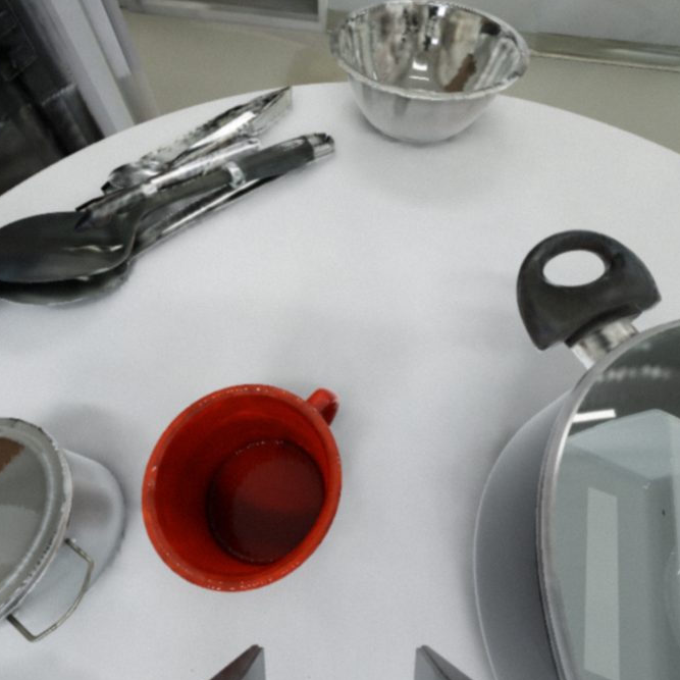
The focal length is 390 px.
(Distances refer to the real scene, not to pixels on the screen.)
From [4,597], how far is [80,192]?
35.9 cm

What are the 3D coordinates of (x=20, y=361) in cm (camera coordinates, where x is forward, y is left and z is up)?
(29.4, 24.4, -1.6)

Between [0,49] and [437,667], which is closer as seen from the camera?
[437,667]

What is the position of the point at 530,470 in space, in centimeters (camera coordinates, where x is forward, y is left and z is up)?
(17.0, -8.2, -5.6)

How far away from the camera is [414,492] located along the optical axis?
256 mm

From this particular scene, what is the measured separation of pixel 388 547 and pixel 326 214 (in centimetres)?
28.7

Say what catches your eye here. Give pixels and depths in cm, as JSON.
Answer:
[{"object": "black kitchen utensils", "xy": [39, 262], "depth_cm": 31.0}, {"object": "red mug", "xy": [238, 533], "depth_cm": 24.1}, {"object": "silver metal utensil", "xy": [138, 172], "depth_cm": 37.8}, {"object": "small steel pot", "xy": [68, 555], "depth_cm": 19.2}, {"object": "steel bowl", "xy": [399, 45], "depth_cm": 45.8}]

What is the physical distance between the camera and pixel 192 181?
36.7cm

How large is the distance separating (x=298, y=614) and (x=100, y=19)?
32.61 inches

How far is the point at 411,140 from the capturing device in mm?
418

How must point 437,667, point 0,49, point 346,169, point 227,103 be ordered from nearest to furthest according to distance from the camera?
point 437,667, point 346,169, point 227,103, point 0,49

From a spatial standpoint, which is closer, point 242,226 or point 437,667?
point 437,667

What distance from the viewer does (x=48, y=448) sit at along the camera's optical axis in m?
0.197

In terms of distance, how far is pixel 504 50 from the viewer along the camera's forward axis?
1.346ft

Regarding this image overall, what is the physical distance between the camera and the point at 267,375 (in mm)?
293

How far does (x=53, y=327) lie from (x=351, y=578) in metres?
0.291

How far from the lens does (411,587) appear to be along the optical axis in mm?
231

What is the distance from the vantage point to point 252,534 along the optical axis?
0.240 metres
